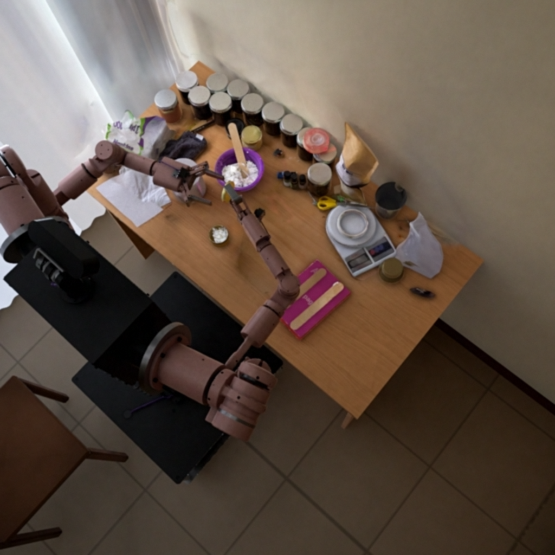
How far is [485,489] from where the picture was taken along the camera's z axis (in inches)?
87.67

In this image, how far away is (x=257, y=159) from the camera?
186.1 cm

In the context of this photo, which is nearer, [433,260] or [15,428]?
[433,260]

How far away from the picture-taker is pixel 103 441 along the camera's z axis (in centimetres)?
237.2

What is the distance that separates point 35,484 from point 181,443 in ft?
1.598

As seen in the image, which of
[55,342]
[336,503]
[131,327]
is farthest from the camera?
[55,342]

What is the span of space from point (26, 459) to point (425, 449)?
4.829 ft

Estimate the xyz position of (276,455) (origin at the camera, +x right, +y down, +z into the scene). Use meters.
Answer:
(-0.005, 0.714, 2.315)

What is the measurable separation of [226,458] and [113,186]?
1.163m

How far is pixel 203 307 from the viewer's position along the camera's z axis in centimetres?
221.2

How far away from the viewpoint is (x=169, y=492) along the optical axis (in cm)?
229.1

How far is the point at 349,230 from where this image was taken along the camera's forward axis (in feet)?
5.843

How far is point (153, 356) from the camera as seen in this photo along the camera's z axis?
3.917 feet

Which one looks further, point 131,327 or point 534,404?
point 534,404

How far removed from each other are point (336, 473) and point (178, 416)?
26.85 inches

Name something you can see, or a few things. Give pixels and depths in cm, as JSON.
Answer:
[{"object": "translucent plastic bag", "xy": [421, 253], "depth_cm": 170.3}, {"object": "white paper napkin", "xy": [126, 187], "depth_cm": 189.3}, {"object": "white kitchen scale", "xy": [360, 257], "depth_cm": 176.8}]

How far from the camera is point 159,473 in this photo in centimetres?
231.7

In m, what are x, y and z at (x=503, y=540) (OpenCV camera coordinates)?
(0.849, 0.988, 2.164)
